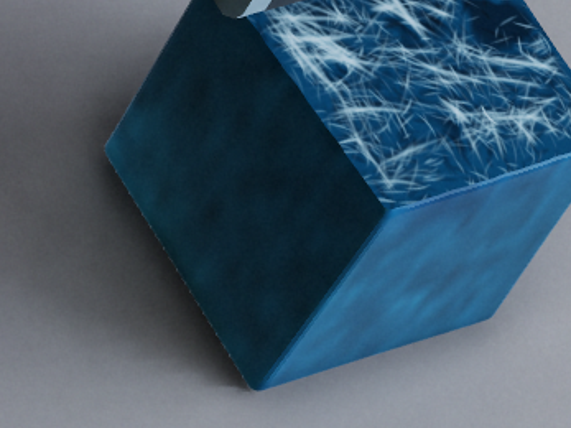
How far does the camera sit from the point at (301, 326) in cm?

51.9 centimeters

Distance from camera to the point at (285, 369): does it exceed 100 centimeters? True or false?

false

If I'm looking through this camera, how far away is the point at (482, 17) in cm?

52.4 centimeters

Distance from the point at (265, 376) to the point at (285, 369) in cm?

0.4 centimeters

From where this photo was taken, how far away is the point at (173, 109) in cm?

52.9 centimeters

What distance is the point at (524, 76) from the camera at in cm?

52.0 centimeters

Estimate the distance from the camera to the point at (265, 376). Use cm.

53.0 centimeters

